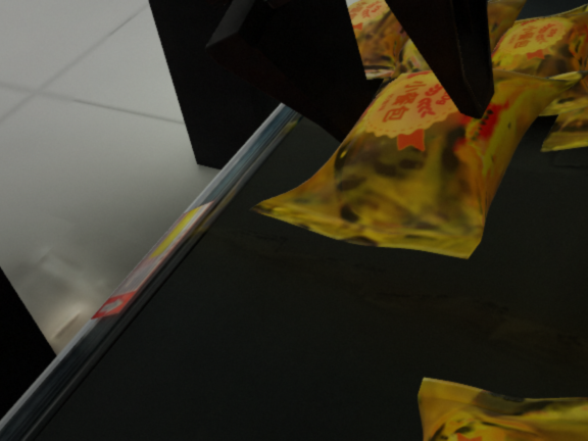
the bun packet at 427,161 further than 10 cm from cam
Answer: Yes
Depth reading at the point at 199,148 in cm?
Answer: 108.5 cm
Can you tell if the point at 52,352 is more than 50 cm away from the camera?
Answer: Yes
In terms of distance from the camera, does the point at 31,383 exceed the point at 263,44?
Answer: Yes
